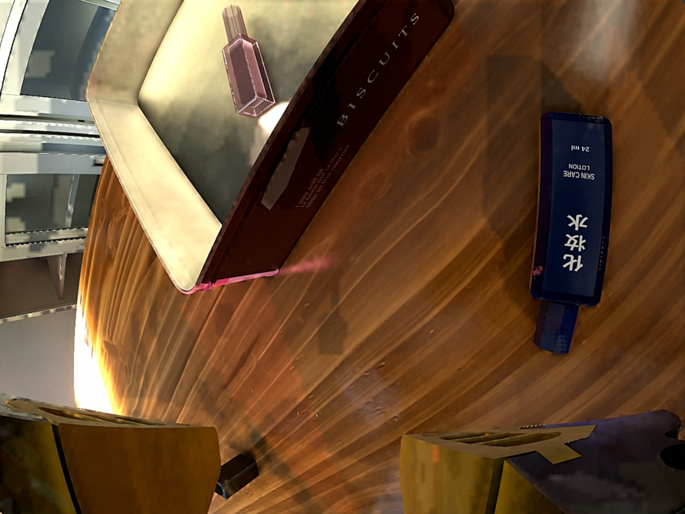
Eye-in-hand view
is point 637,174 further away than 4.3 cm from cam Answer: yes
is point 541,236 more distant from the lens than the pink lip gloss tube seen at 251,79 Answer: no
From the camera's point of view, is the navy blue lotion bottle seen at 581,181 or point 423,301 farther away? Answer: point 423,301
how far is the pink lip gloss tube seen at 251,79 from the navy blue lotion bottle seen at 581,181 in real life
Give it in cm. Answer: 16.5
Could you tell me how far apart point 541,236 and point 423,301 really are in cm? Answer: 6.2
